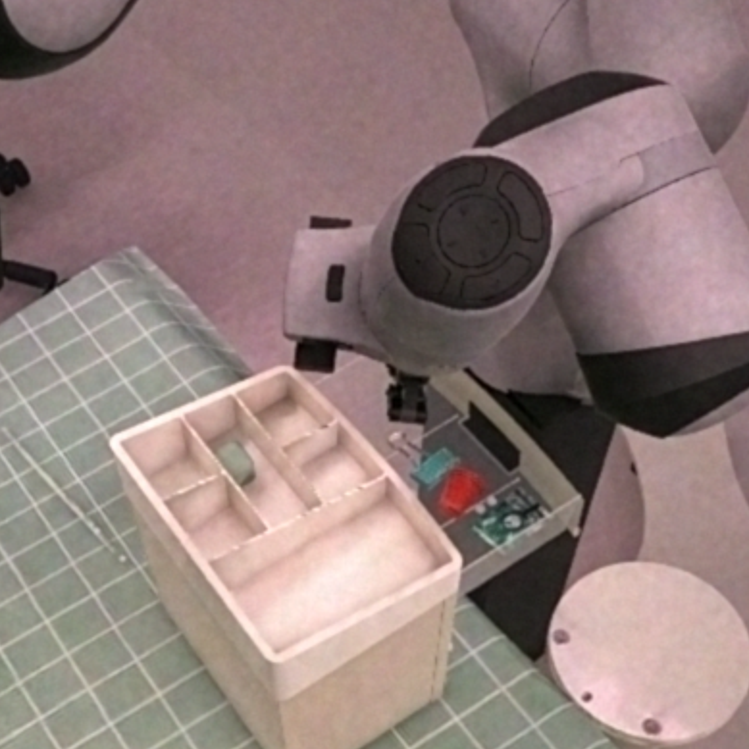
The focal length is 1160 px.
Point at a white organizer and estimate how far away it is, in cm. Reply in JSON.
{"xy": [334, 592], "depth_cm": 79.9}
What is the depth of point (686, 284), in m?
0.542
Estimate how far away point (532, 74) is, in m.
0.833
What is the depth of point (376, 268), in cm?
56.0
